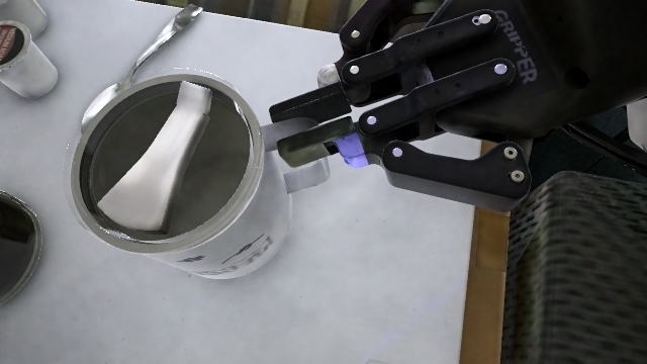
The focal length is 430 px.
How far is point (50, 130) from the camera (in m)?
0.354
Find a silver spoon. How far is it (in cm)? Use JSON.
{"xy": [165, 34], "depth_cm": 37.8}
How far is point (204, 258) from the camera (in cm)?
20.7
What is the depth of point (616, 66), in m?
0.162
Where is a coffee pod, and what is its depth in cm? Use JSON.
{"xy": [29, 68], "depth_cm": 34.0}
